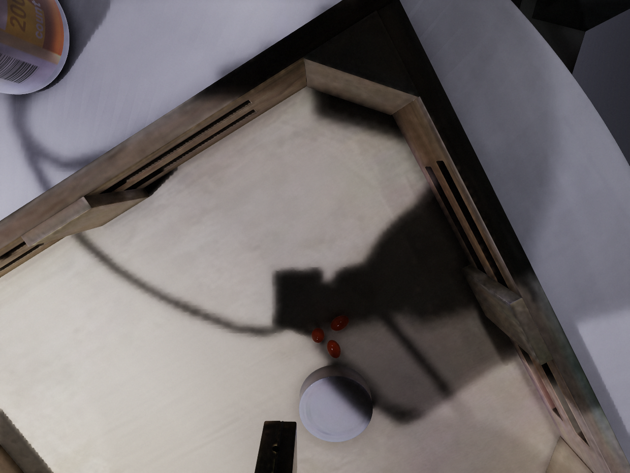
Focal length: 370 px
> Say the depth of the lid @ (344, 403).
0.20 meters
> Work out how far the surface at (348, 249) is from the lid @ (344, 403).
0.08 meters
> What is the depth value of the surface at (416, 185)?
0.19 meters
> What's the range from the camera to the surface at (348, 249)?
0.19 meters
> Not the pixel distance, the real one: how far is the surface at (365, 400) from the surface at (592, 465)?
0.11 meters
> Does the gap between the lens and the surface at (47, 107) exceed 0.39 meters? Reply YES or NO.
NO
